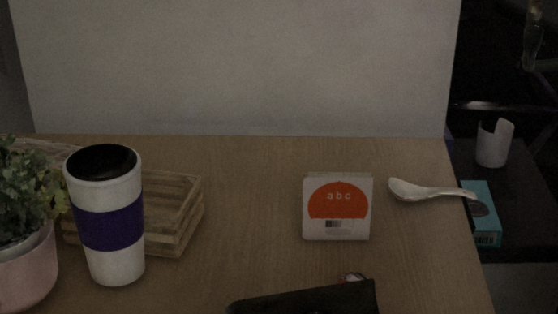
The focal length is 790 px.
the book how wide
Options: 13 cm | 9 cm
9 cm
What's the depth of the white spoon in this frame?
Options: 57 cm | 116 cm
116 cm
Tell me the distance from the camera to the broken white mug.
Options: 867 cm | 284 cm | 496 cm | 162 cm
162 cm
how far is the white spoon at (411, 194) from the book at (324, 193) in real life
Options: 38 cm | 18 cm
18 cm
